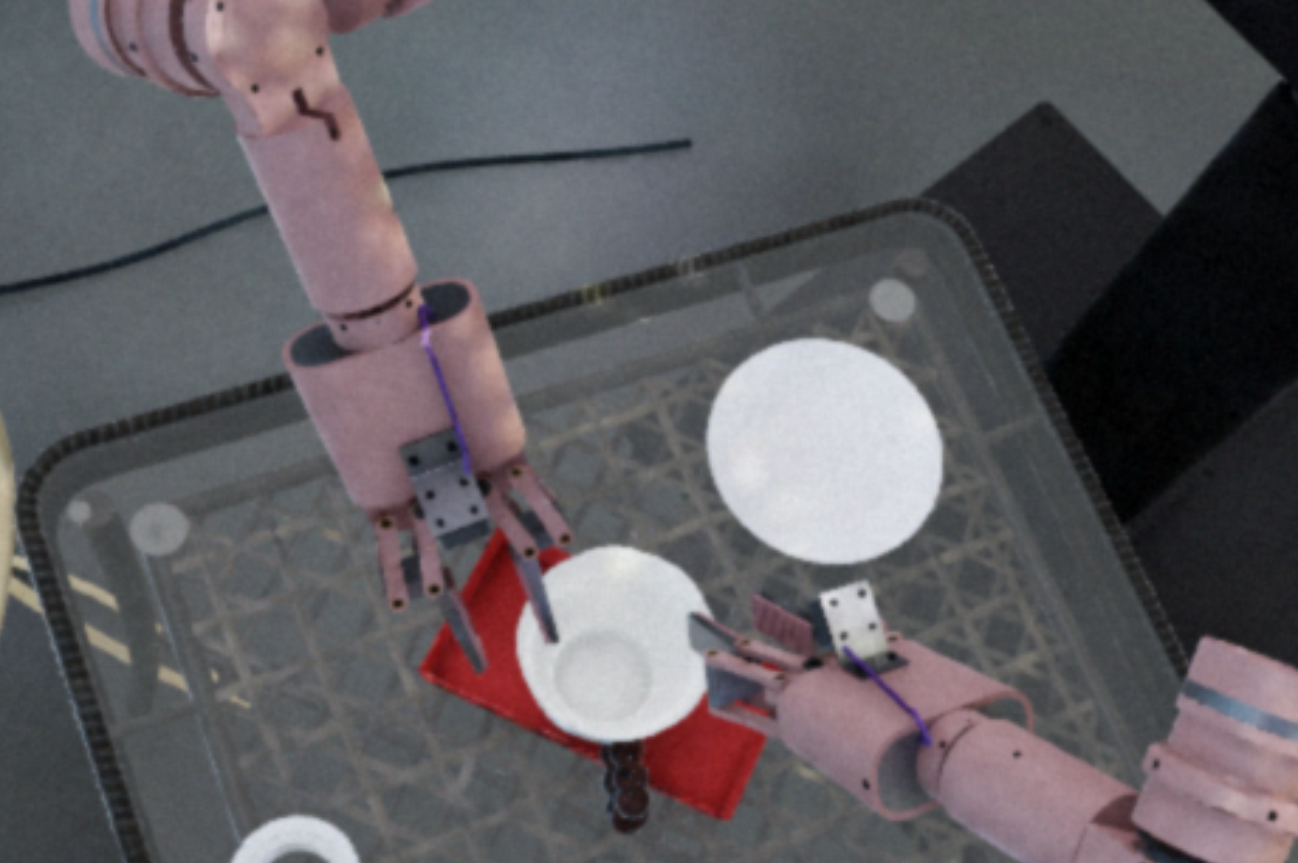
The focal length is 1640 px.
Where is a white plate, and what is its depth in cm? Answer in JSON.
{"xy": [777, 438], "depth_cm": 104.9}
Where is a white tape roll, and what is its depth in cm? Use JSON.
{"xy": [297, 833], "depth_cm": 88.0}
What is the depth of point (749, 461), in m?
1.04
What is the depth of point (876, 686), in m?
0.74
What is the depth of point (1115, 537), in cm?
107.9
